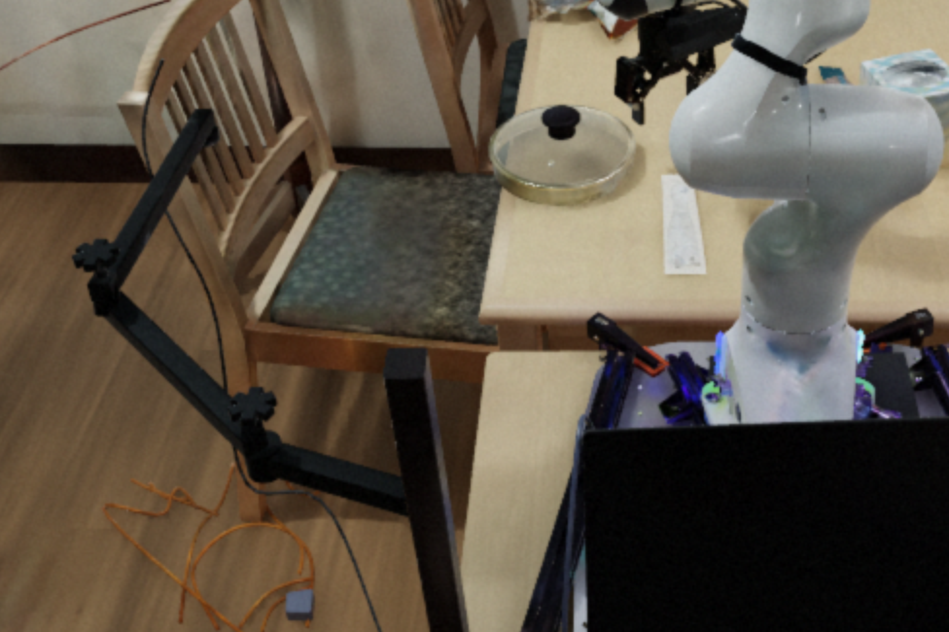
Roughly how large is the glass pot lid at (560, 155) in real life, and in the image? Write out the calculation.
True size ≈ 19.8 cm
Opposite edges: (490, 155), (633, 155)
Size in pixels = 633 - 490 = 143 px
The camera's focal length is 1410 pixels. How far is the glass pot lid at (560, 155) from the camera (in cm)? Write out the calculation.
Depth = focal length * true size / size in pixels = 1410 * 19.8 / 143 = 195.2 cm
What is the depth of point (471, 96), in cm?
310.1
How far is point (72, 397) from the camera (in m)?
2.68
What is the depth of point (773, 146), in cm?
127.6
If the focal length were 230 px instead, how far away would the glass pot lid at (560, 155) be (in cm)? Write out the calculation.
Depth = focal length * true size / size in pixels = 230 * 19.8 / 143 = 31.8 cm
